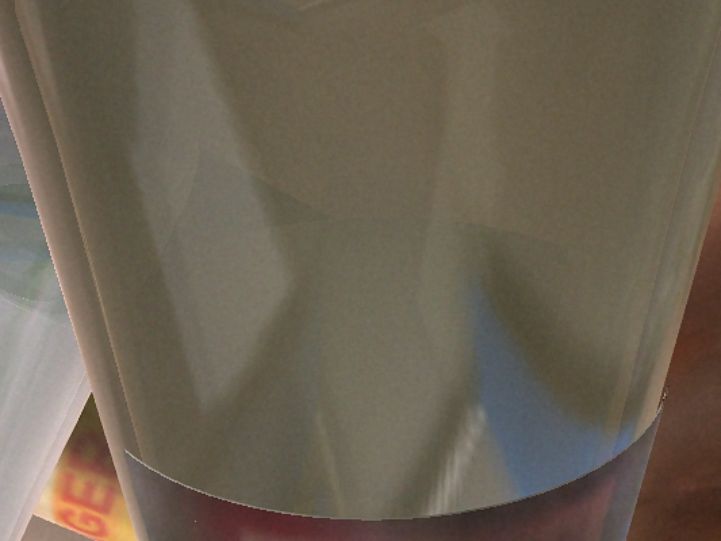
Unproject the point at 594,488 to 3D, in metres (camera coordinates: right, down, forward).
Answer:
(0.019, 0.017, 0.037)

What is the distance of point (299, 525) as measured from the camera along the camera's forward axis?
33 mm

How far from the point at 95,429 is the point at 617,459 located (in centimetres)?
15.6

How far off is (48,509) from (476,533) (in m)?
0.169

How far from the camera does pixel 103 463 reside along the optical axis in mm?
146

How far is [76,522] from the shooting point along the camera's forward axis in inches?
5.96

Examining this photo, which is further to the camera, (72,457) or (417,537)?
(72,457)

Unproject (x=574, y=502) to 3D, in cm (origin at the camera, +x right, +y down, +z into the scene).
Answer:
(1.7, 1.8, 3.6)

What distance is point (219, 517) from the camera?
35 mm

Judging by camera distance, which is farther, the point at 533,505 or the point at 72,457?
the point at 72,457

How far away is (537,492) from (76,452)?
0.511ft

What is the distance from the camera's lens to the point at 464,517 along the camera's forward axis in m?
0.033

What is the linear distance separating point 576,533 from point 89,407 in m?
0.153

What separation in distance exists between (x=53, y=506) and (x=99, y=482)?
0.059 ft

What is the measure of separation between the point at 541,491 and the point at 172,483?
2.8 centimetres

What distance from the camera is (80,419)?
14.5 cm

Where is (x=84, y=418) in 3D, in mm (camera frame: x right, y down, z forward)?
(-88, 47, 146)

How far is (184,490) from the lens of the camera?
1.40 inches

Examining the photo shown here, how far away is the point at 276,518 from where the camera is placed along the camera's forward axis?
0.109 ft

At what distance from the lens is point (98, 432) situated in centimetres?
14.7
